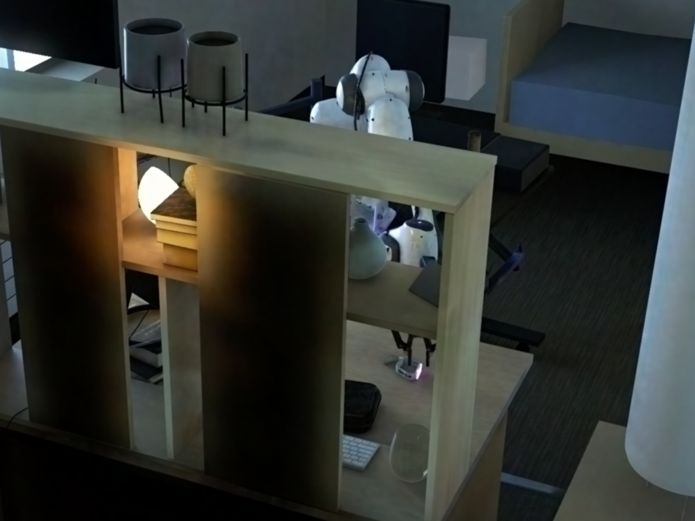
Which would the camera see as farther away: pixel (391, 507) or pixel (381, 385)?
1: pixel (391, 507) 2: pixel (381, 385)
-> 2
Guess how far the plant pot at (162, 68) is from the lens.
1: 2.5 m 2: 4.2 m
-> 1
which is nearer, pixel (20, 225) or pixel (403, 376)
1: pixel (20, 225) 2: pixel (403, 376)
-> 1
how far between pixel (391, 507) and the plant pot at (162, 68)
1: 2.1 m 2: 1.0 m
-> 2
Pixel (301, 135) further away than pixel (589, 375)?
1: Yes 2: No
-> 2
